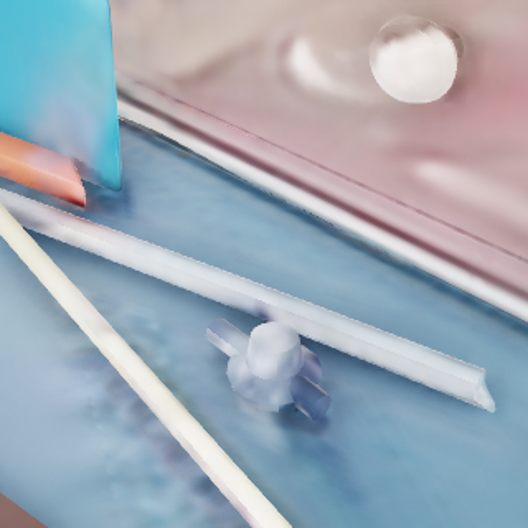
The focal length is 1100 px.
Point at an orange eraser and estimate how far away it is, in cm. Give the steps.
Pixel: (42, 160)
Opposite edges: (19, 183), (34, 144)
Span in the image = √((34 - 19)² + (183 - 144)²) = 42 px
Actual span ≈ 1.2 cm
Depth = focal length × actual span / span in the image = 1100 × 1.2 / 42 = 31.4 cm
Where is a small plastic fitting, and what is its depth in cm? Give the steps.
Pixel: (282, 378)
Opposite edges: (232, 387), (308, 348)
Span in the image = √((308 - 232)² + (387 - 348)²) = 85 px
Actual span ≈ 1.9 cm
Depth = focal length × actual span / span in the image = 1100 × 1.9 / 85 = 24.6 cm
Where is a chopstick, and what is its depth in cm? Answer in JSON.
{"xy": [137, 375], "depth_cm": 22.7}
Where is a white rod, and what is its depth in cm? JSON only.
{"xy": [187, 269], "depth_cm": 26.4}
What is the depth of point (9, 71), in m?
0.305
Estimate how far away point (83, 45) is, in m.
0.281
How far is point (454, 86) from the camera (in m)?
0.245
